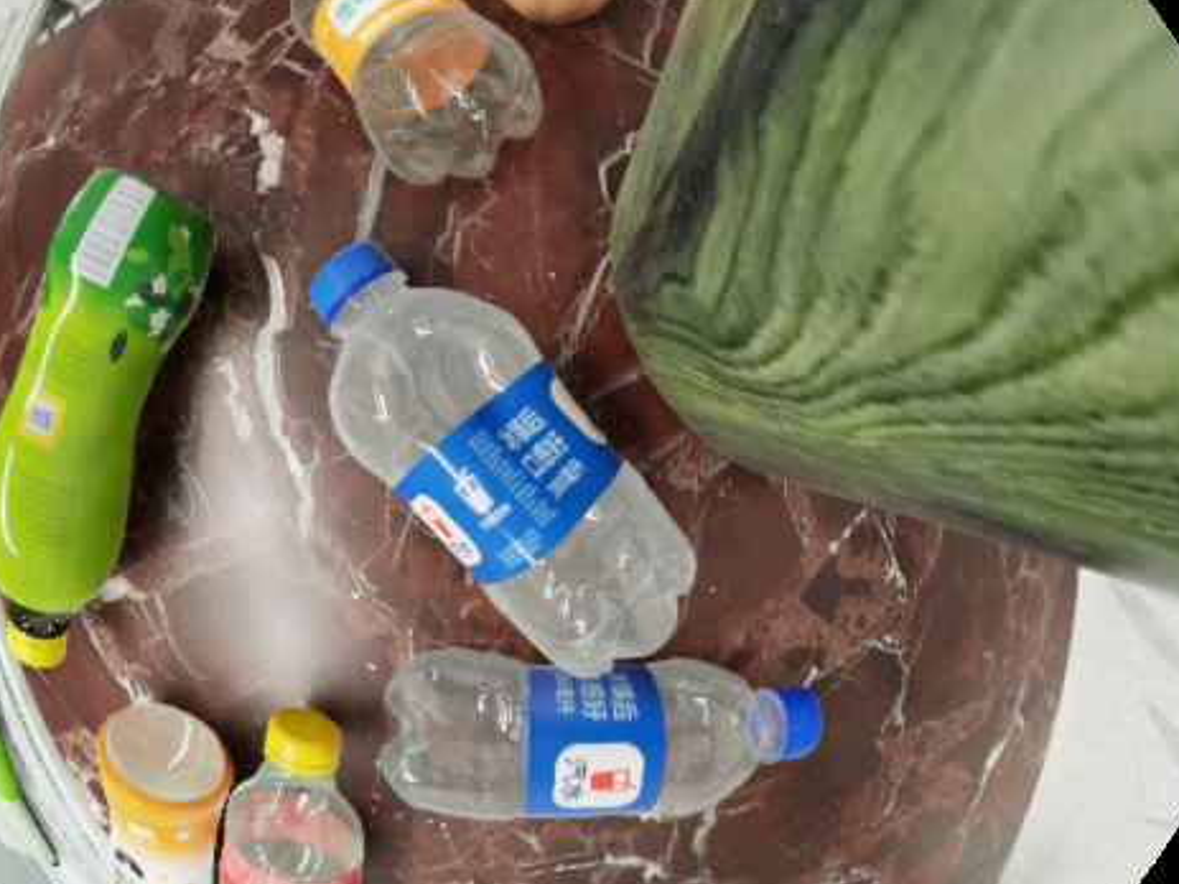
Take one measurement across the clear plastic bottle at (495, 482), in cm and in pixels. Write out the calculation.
Real span ≈ 5.7 cm
Edge pixels: (438, 537), (577, 405)
Apparent span = √((577 - 438)² + (537 - 405)²) = 192 px
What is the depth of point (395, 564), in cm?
17.9
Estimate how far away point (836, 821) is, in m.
0.203
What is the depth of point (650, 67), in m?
0.192
